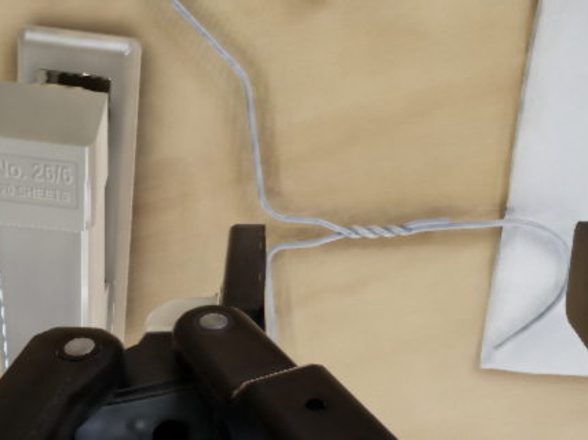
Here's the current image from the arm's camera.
So how far is pixel (467, 282) from the stapler at (42, 216)?
1) 7 centimeters 2) 15 centimeters 3) 11 centimeters 4) 23 centimeters
Answer: 2
Depth estimate for the thin wire at (446, 224), please.
1) 20 centimeters 2) 29 centimeters
Answer: 2
Pixel (467, 282) farther than the stapler at (42, 216) by?
1) 14 centimeters 2) 7 centimeters 3) 4 centimeters
Answer: 2
Compare the depth of pixel (333, 19) and pixel (90, 124); which is closer to the camera?
1) pixel (90, 124) 2) pixel (333, 19)
Answer: 1
